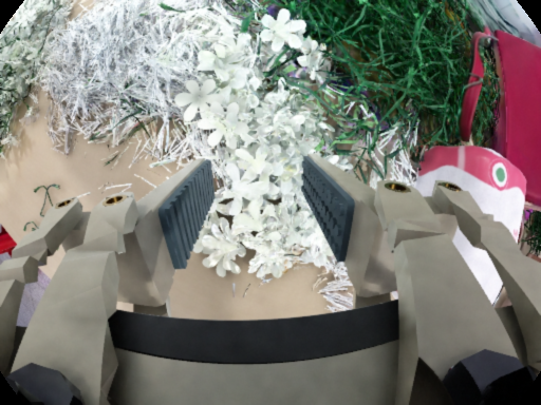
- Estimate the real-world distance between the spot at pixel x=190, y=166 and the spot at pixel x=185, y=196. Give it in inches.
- It's about 1.1 inches.
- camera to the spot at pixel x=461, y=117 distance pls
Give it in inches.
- It's about 4.6 inches away.
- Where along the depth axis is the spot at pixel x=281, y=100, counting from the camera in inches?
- The camera is 5.0 inches from the spot at pixel x=281, y=100.
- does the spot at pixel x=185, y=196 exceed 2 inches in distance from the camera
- yes
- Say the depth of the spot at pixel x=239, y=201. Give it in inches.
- It's 5.7 inches away.
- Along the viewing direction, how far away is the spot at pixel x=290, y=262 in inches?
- 6.6 inches, roughly.
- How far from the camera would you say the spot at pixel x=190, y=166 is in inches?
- About 3.3 inches from the camera.
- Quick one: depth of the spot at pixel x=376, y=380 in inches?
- About 0.5 inches.
